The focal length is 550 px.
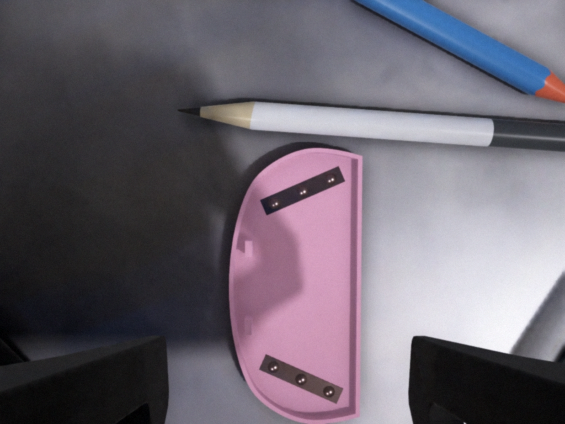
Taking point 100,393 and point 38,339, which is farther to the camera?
point 38,339

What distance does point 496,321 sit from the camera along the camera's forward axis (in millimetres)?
148

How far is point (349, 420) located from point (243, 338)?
37mm

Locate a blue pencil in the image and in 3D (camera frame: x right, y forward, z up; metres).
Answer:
[399, 13], at (0.030, 0.140, 0.050)

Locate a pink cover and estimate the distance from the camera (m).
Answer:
(319,266), 0.145 m

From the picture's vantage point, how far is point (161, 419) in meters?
0.101

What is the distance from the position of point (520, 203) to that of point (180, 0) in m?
0.106

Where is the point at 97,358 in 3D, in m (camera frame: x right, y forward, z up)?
(-0.024, 0.071, -0.019)

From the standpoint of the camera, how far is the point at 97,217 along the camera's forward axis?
147 mm

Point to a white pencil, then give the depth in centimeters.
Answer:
(497, 129), 14.0 centimeters

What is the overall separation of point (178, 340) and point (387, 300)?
0.188 feet

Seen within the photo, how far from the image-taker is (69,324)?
148 mm

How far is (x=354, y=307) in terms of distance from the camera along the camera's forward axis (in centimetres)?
14.5

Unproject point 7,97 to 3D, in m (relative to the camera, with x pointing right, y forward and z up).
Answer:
(-0.073, 0.146, 0.031)

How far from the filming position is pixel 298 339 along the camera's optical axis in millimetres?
145

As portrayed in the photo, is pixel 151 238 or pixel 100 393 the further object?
pixel 151 238

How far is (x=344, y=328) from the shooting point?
145mm

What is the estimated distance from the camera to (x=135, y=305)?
0.148 m

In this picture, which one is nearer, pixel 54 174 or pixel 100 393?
pixel 100 393

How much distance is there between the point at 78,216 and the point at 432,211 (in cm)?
9.5
